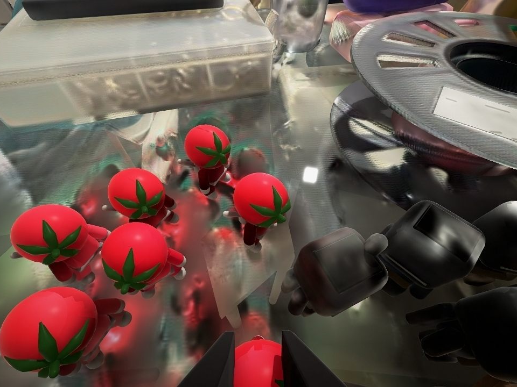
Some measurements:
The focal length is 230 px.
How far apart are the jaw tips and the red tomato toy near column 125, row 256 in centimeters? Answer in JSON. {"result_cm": 5.7}
